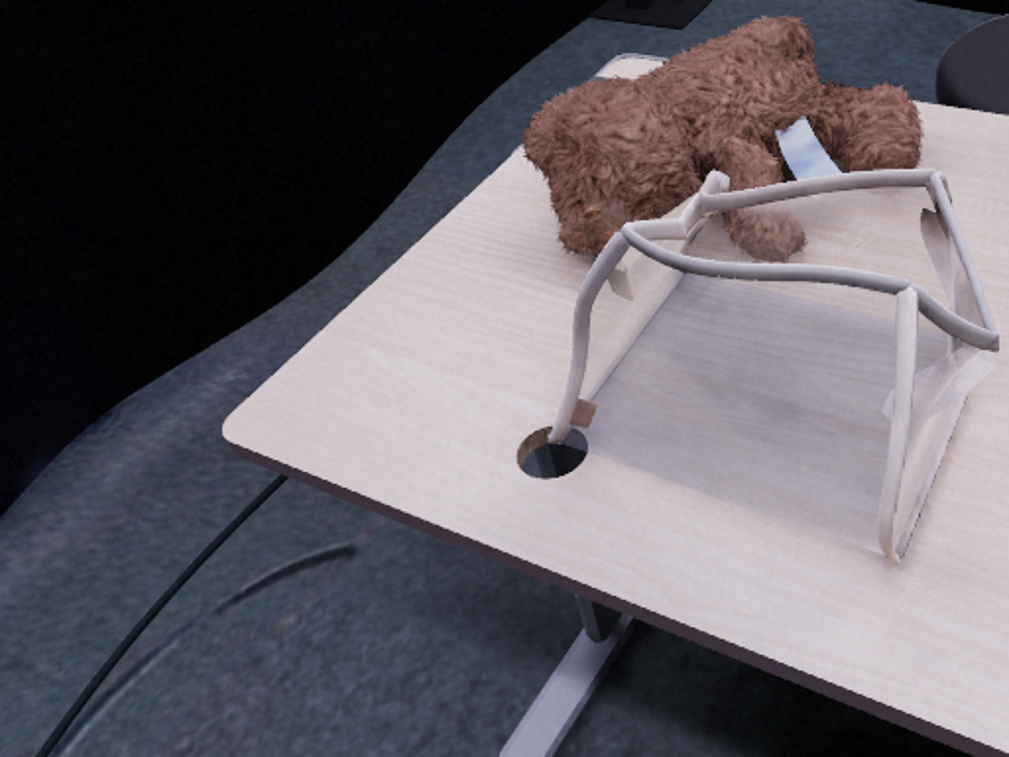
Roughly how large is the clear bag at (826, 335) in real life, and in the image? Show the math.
Physical size ≈ 21.9 cm
Edge pixels: (598, 255), (971, 387)
Size in pixels = √((971 - 598)² + (387 - 255)²) = 396 px
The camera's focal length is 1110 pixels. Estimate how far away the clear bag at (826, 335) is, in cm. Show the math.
Depth = focal length · physical size / size in pixels = 1110 · 21.9 / 396 = 61.4 cm
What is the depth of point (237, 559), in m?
1.518
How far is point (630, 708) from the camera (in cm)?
128.2
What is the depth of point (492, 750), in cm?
126.2
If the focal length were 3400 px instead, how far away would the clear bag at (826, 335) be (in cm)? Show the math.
Depth = focal length · physical size / size in pixels = 3400 · 21.9 / 396 = 188.0 cm
